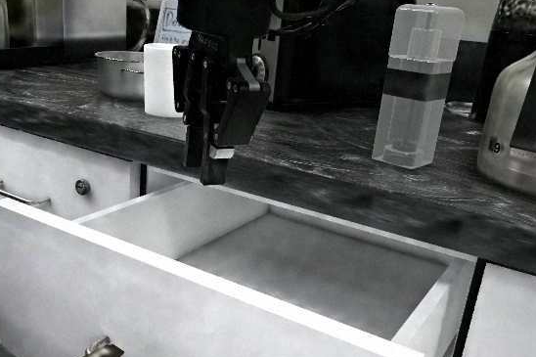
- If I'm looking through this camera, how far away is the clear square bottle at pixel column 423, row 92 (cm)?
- 56.2 cm
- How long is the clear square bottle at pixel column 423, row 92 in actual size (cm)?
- 10.4 cm
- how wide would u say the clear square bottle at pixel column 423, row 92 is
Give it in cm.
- 6.3 cm
